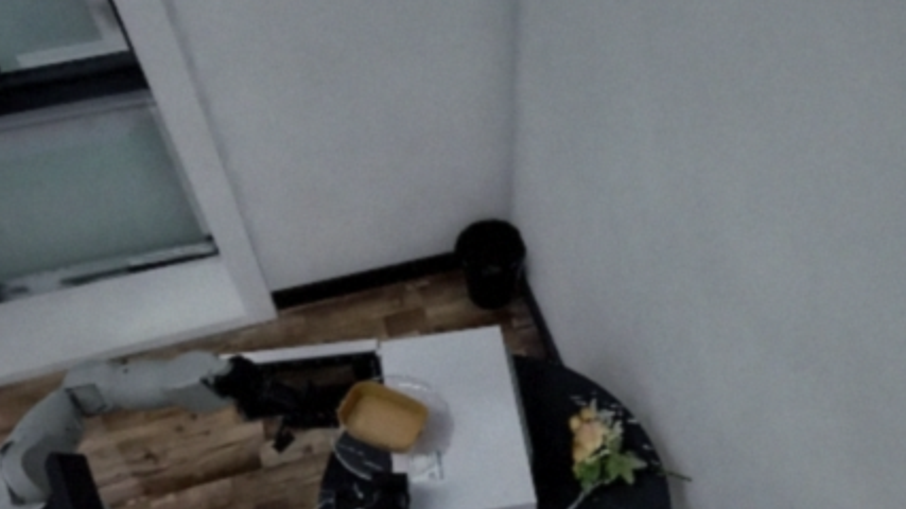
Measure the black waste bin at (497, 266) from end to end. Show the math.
Physical size ≈ 32.6 cm
Endpoints: (480, 220), (507, 304)
Size in the image = √((507 - 480)² + (304 - 220)²) = 88 px
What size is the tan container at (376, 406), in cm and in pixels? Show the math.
Physical size ≈ 16.4 cm
Endpoints: (346, 399), (419, 436)
Size in the image = √((419 - 346)² + (436 - 399)²) = 82 px
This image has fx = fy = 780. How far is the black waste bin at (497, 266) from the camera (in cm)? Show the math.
Distance = focal length · physical size / size in the image = 780 · 32.6 / 88 = 289.0 cm
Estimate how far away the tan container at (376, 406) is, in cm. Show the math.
Distance = focal length · physical size / size in the image = 780 · 16.4 / 82 = 156.0 cm
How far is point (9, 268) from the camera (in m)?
2.841
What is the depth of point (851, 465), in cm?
121.4
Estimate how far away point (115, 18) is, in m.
2.236
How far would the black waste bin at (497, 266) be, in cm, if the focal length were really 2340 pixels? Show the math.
Distance = focal length · physical size / size in the image = 2340 · 32.6 / 88 = 866.9 cm
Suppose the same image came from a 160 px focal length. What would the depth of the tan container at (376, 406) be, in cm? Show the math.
Distance = focal length · physical size / size in the image = 160 · 16.4 / 82 = 32.0 cm
